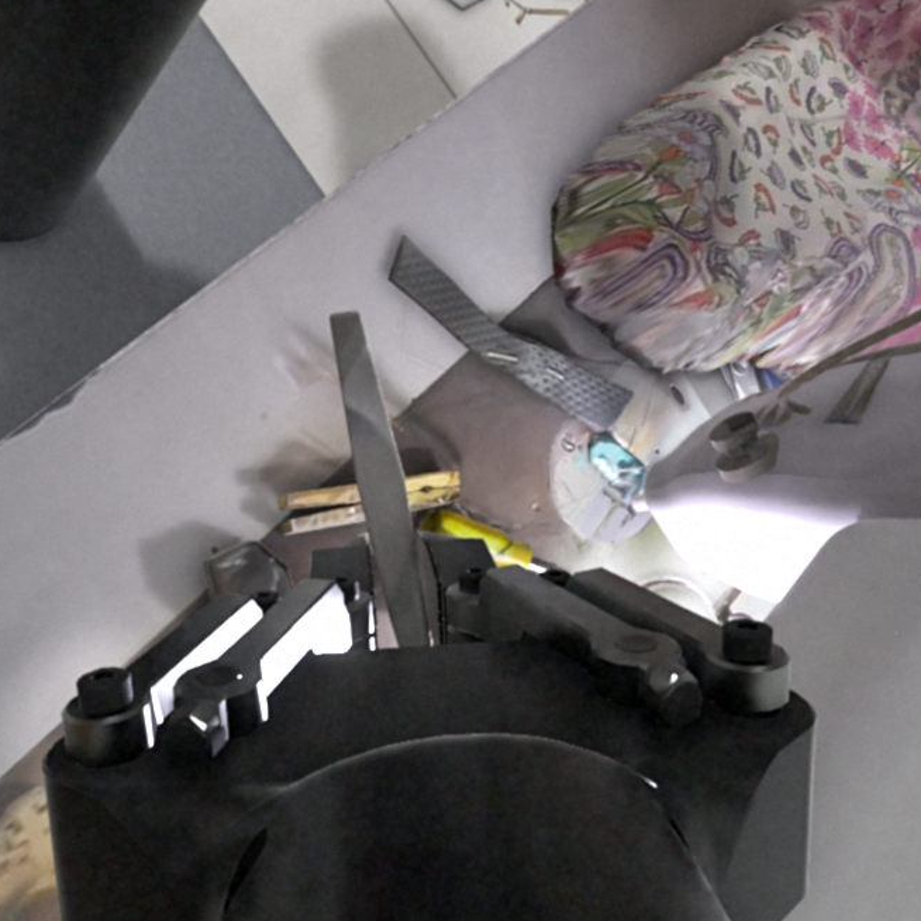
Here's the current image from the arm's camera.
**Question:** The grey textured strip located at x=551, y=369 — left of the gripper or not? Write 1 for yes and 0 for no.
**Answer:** 0

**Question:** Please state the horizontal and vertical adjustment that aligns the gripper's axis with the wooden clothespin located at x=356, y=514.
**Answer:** 0.6 cm to the left / 3.5 cm down

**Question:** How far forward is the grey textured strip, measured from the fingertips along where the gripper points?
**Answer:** 20.6 cm

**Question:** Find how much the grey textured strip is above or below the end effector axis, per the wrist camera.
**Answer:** 1.2 cm up

